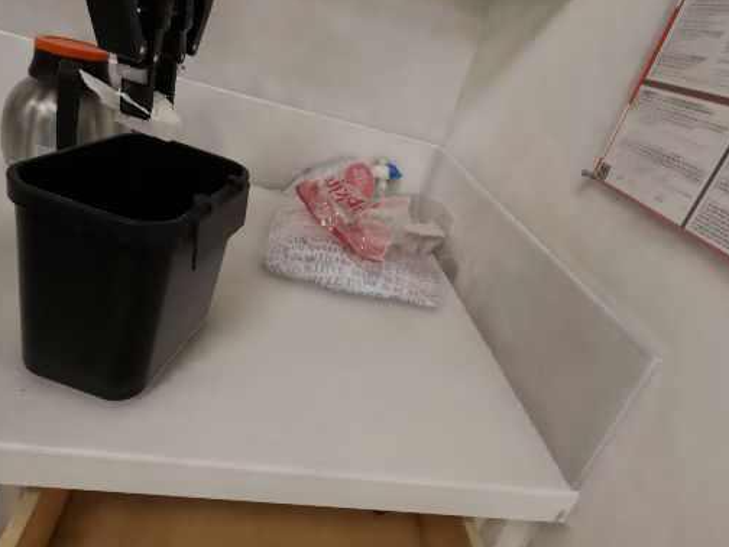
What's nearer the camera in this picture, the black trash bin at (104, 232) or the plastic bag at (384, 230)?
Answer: The black trash bin.
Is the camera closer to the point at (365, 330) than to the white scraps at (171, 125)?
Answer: No.
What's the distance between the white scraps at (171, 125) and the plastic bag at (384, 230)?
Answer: About 33.7 centimetres, straight-line.
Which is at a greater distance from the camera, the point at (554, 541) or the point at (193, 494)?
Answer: That's the point at (554, 541).
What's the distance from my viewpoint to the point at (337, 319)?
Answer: Approximately 60.2 centimetres.
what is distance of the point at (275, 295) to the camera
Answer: It's 60.7 centimetres away.
